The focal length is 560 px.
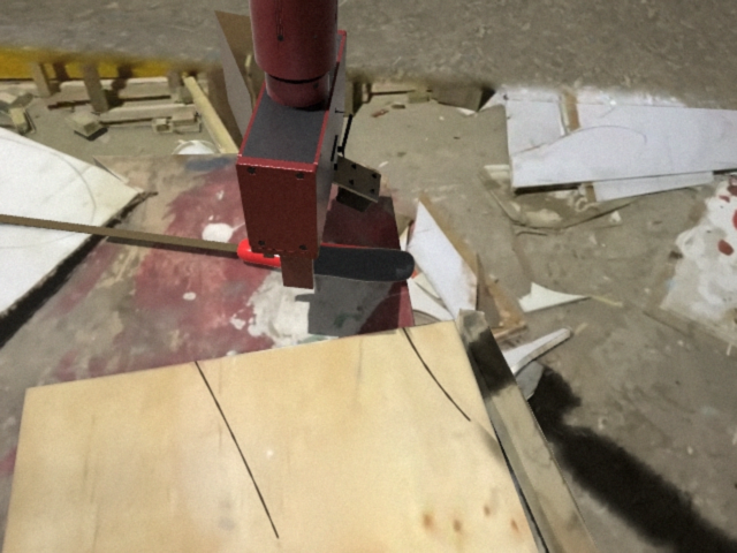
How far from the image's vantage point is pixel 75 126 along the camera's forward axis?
1.197m

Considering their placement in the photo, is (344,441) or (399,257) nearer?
(344,441)

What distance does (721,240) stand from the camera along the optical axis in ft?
3.763

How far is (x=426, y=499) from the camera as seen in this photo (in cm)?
36.1

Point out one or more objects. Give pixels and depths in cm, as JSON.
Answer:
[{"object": "pale offcut", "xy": [540, 300], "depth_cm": 101.8}, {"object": "white offcut", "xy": [638, 165], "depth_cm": 125.3}]

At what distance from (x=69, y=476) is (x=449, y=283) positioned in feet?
2.425

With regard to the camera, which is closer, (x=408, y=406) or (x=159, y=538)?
(x=159, y=538)

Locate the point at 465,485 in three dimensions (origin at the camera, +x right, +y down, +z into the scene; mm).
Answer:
(64, 137, 368)

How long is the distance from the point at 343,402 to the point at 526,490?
362 millimetres

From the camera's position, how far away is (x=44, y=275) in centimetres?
43.9

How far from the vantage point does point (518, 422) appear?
2.224ft

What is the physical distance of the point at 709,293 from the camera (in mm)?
1061

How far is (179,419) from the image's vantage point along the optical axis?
0.383 m

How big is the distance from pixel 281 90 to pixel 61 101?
117.3 centimetres

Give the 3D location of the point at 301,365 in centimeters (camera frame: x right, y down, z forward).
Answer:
(-4.9, 6.6, 41.3)

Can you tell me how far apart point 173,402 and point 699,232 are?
113.4cm

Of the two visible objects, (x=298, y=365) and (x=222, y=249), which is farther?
(x=222, y=249)

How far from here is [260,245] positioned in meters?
0.345
